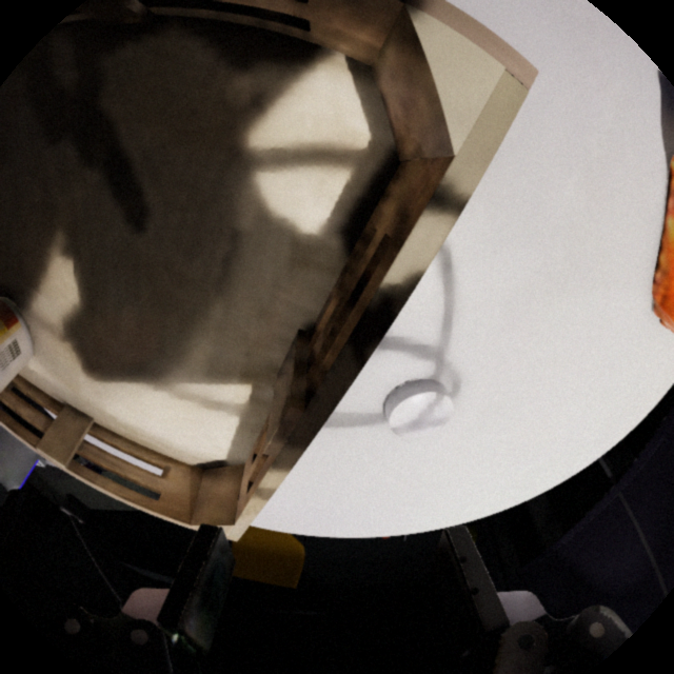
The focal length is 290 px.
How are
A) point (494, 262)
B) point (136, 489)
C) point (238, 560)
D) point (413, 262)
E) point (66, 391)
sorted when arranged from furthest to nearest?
1. point (238, 560)
2. point (136, 489)
3. point (66, 391)
4. point (494, 262)
5. point (413, 262)

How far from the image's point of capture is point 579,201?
0.333 ft

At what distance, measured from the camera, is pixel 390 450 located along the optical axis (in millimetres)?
189

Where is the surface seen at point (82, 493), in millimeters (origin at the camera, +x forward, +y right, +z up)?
(460, -656, -403)

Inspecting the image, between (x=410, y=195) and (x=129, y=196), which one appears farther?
(x=129, y=196)

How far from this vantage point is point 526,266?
0.399 ft

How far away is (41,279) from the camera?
0.105 metres

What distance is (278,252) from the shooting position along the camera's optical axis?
0.112 m

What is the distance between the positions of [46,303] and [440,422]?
0.256m

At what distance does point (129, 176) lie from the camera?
3.46 inches

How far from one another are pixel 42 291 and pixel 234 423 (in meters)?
0.152

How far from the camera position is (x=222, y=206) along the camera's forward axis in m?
0.101

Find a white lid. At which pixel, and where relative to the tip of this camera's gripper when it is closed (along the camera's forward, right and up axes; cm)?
(420, 413), offset (7.7, 4.8, 2.2)

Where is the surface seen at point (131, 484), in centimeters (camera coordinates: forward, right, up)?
(38.3, -37.4, -26.8)

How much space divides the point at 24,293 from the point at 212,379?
0.150 m

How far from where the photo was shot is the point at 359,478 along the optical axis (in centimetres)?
20.8

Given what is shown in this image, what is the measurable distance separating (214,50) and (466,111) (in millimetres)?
99

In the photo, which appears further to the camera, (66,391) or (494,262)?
(66,391)
